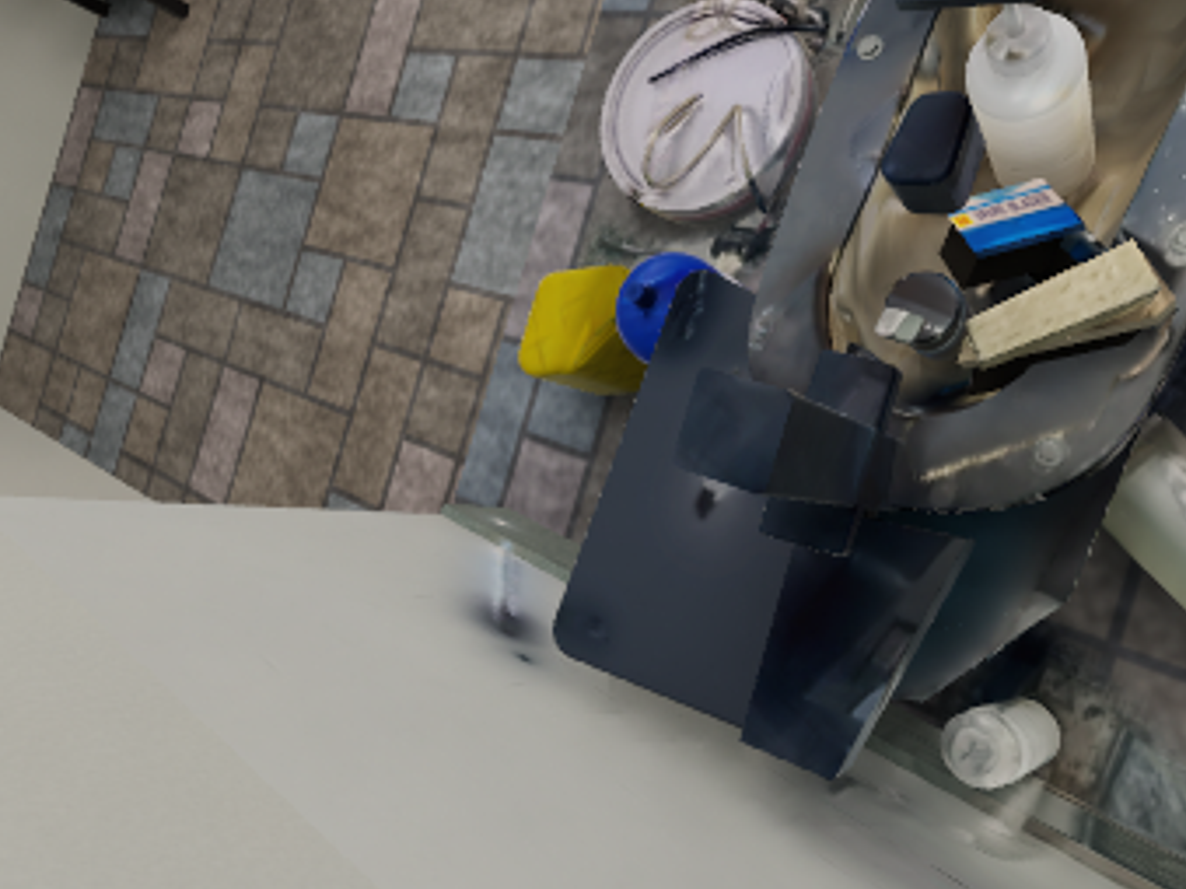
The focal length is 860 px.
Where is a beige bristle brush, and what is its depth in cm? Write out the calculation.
Pixel: (1093, 292)
Opposite edges: (972, 367), (1157, 275)
Span in pixels = √((1157 - 972)² + (367 - 275)²) = 207 px
Real span ≈ 10.5 cm
Distance from the camera = focal length · real span / span in pixels = 860 · 10.5 / 207 = 43.6 cm
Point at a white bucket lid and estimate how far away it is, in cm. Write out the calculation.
Pixel: (774, 155)
Opposite edges: (658, 216), (763, 7)
Span in pixels = √((763 - 658)² + (216 - 7)²) = 234 px
Real span ≈ 26.8 cm
Distance from the camera = focal length · real span / span in pixels = 860 · 26.8 / 234 = 98.5 cm
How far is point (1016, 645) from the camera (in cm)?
82.7
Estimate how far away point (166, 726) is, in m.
0.439
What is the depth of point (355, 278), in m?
1.406
